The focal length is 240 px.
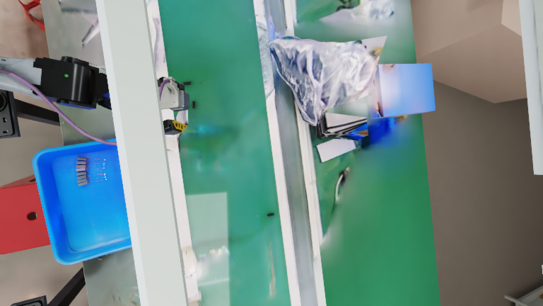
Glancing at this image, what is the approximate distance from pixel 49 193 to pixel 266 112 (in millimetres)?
767

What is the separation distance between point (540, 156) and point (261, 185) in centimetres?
83.8

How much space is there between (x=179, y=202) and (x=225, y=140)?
286mm

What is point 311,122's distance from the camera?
1027mm

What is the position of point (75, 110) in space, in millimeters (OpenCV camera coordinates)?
(-634, -136, 786)

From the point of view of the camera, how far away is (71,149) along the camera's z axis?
756 mm

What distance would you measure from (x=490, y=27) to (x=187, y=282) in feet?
7.308

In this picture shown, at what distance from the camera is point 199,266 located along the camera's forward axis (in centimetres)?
91.6

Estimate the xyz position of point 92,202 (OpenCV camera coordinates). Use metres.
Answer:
(-0.586, 0.164, 0.799)

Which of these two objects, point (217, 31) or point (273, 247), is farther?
point (273, 247)

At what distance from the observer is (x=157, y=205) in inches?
11.20

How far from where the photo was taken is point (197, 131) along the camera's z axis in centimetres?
91.6

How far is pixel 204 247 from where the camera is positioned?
3.028 feet

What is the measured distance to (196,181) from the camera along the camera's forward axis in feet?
2.997

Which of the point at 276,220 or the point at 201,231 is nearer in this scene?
the point at 201,231

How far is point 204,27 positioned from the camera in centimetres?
92.5

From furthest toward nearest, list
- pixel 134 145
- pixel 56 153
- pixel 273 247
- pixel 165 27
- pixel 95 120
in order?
1. pixel 273 247
2. pixel 165 27
3. pixel 95 120
4. pixel 56 153
5. pixel 134 145
